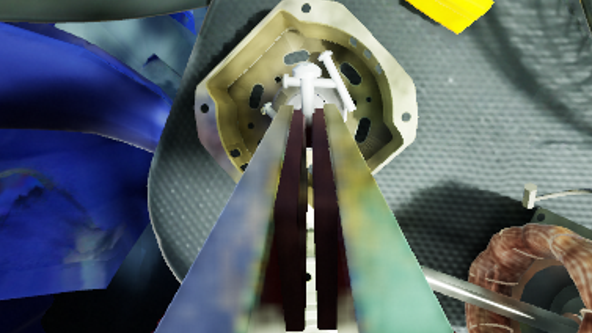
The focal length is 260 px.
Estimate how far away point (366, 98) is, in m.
0.150
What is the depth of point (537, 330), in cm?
12.7
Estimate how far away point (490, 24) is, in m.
0.142
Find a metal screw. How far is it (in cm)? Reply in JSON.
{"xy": [338, 82], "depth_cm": 14.1}
